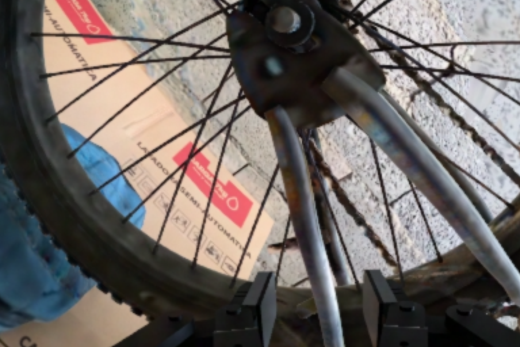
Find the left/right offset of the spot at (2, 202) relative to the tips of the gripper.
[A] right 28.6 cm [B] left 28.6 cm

[B] left 28.6 cm

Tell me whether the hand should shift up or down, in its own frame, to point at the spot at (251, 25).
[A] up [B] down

[A] up

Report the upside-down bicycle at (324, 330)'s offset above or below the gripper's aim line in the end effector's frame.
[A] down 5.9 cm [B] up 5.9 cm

[A] down 5.9 cm

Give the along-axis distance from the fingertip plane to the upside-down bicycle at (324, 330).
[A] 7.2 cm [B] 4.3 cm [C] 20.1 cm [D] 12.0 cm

[A] 7.2 cm

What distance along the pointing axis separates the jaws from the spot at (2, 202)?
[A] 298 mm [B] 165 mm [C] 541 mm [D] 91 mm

[D] 91 mm

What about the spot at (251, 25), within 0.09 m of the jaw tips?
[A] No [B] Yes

[A] No

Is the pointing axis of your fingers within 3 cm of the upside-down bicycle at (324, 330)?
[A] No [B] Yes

[A] No

